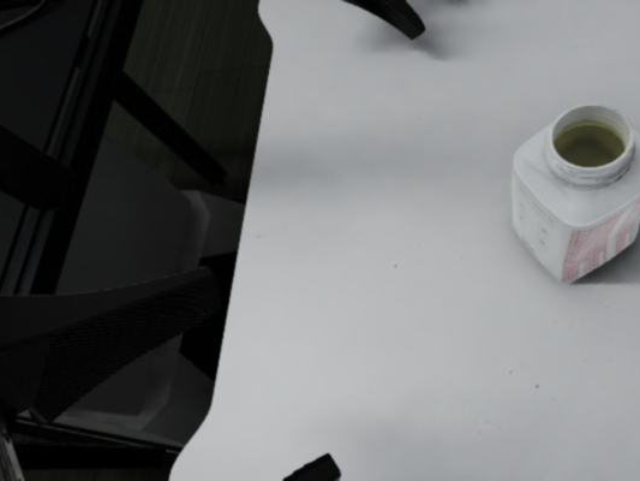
I want to know how far point <416, 279> is from the camera. Answer in m. -> Roughly 0.394 m.
please estimate depth for the yogurt drink bottle at <573, 161>
Answer in m. -> Roughly 0.325 m.
How much deeper does point <461, 174> sit in the image than point <639, 313>? Answer in m. -> Roughly 0.068 m.
what depth is point <581, 27> at
Answer in m. -> Roughly 0.420 m.
